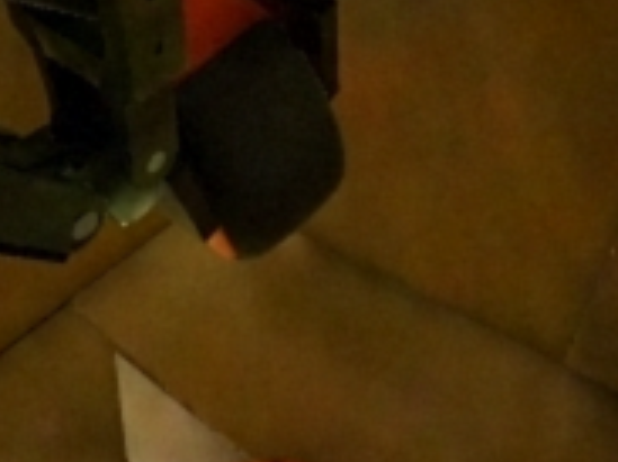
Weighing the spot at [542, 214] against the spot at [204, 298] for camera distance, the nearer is the spot at [542, 214].
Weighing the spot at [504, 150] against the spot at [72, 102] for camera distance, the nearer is the spot at [72, 102].
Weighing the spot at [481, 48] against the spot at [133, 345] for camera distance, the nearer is the spot at [481, 48].
